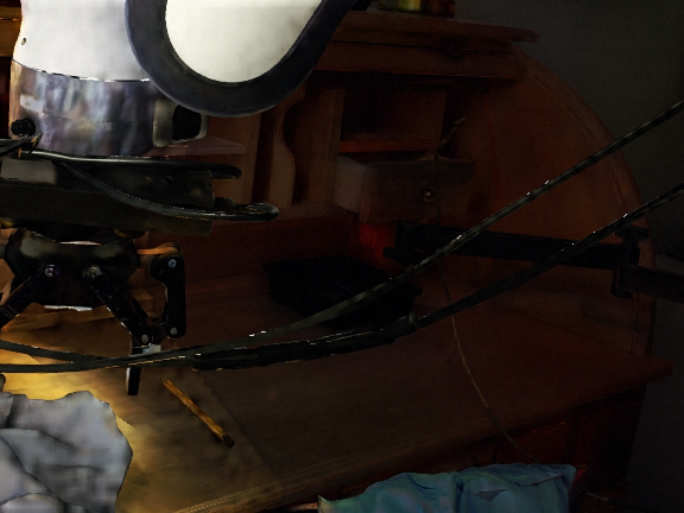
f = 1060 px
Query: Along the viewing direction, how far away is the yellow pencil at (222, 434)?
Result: 3.5 feet
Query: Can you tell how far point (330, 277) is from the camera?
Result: 5.3 feet
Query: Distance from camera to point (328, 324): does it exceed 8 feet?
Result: No
